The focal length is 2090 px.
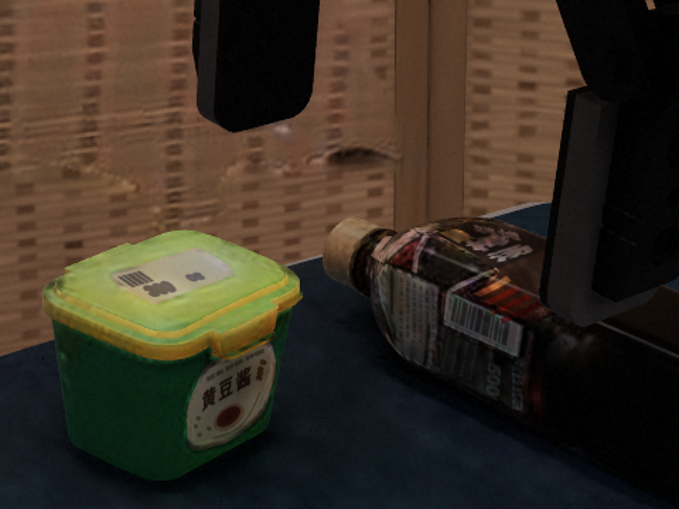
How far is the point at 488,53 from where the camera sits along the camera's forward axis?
1.58 meters

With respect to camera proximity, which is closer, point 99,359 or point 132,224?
point 99,359

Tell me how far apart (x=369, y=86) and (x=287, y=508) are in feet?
2.62

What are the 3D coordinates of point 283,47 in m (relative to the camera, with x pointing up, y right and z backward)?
(0.037, -0.010, -0.375)

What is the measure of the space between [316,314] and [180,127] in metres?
0.56

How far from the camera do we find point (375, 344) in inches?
37.32

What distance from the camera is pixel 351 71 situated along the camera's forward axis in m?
1.56

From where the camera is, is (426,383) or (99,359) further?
(426,383)

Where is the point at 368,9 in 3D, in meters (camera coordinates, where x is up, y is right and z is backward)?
(0.182, 0.022, -1.550)

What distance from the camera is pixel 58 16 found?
1.44m

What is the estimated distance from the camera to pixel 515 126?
62.97 inches

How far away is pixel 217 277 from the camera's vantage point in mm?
834

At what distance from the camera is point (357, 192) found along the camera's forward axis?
5.256 feet

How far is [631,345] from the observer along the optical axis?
2.701 feet

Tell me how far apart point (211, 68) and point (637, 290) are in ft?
0.31

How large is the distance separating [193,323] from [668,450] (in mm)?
192

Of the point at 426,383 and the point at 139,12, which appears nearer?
the point at 426,383
